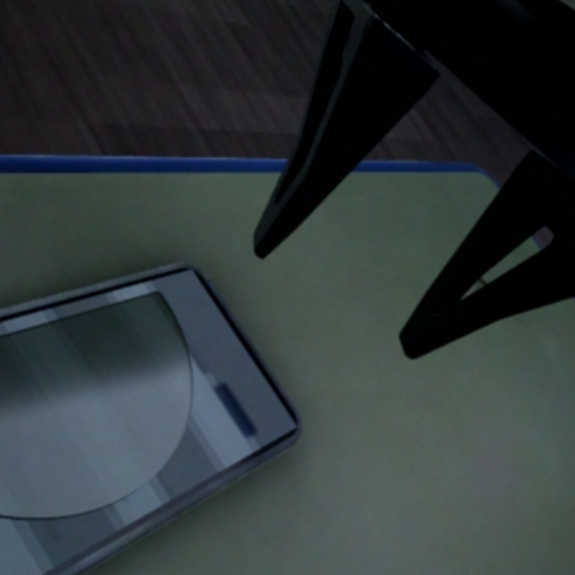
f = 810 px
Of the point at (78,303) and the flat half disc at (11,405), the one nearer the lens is the flat half disc at (11,405).
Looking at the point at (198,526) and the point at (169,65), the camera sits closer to the point at (198,526).
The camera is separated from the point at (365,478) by 291 millimetres.
